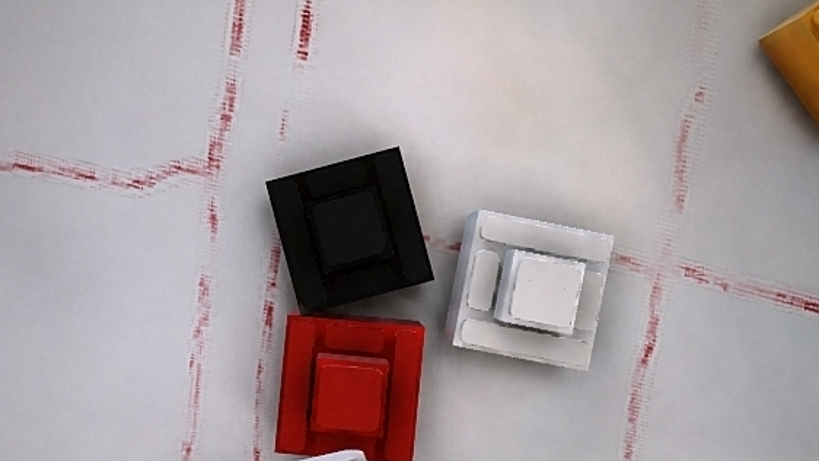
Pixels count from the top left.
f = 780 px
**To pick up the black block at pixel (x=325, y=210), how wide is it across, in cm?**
3.2 cm.

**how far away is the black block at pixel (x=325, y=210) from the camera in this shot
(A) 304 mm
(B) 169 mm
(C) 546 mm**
(B) 169 mm

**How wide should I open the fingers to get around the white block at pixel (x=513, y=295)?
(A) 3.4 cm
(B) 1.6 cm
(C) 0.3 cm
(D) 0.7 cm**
(A) 3.4 cm

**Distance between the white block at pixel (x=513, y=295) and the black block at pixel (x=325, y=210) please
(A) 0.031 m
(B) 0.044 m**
(B) 0.044 m

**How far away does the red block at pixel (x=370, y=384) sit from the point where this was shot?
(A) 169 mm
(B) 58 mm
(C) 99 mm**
(A) 169 mm

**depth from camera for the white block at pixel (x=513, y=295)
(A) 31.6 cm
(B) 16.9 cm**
(B) 16.9 cm

